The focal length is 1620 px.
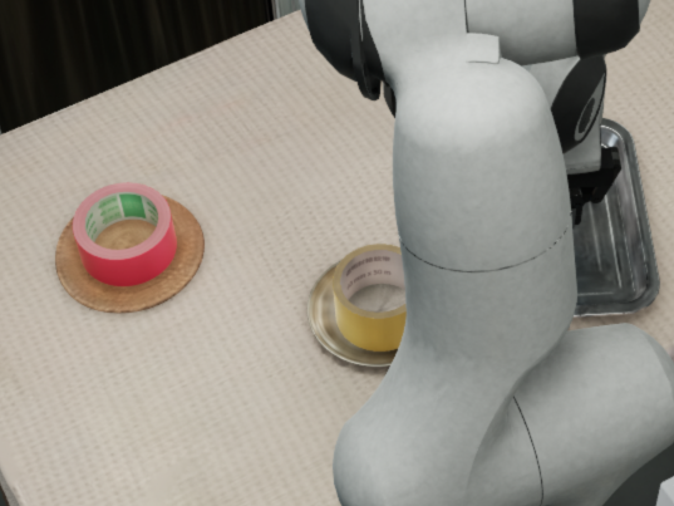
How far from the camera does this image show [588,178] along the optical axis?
4.868 feet

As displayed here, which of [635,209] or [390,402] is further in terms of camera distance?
[635,209]

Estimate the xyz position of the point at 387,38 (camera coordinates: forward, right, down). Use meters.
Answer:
(0.980, 0.030, -0.129)

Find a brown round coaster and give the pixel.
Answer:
(191, 232)

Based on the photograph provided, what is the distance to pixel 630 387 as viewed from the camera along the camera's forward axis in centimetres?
110.8

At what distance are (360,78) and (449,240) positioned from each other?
0.11 meters

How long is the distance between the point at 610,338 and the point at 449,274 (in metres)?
0.19

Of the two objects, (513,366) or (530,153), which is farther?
(513,366)

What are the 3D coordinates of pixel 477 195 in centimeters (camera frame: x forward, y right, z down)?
(95.3, 8.3, -3.4)

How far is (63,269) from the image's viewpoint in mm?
1689

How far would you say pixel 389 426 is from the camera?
108.3 centimetres

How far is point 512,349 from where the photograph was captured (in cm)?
102.3

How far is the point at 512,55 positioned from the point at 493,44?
25mm

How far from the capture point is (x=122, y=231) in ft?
5.63

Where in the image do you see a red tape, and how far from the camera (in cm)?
[121,268], 164.5 cm

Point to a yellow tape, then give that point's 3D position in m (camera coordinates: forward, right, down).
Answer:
[359, 322], at (1.576, 0.022, 0.067)

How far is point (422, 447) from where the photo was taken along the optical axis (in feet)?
3.51

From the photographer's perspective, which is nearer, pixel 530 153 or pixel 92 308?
pixel 530 153

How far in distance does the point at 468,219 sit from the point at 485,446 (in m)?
0.18

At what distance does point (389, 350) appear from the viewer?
160.9 cm
